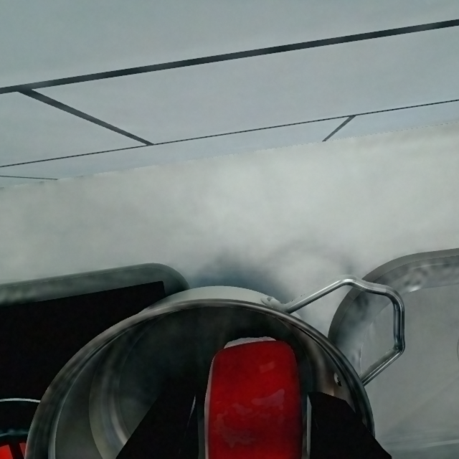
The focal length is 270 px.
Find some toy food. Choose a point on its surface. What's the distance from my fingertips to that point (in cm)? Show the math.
Where the fingertips would meet: at (254, 411), depth ≈ 9.7 cm
Toy food: at (252, 386), depth ≈ 7.8 cm
Forward = object depth - fingertip depth = 7.8 - 9.7 = -1.9 cm
Right of the fingertips ≈ 0.0 cm
Down from the fingertips ≈ -2.0 cm
Total distance = √(forward² + right² + down²) = √((-1.9)² + 0.0² + (-2.0)²) = 2.8 cm
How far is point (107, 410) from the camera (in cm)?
10.3
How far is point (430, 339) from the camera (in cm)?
18.2
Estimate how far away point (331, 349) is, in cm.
7.8
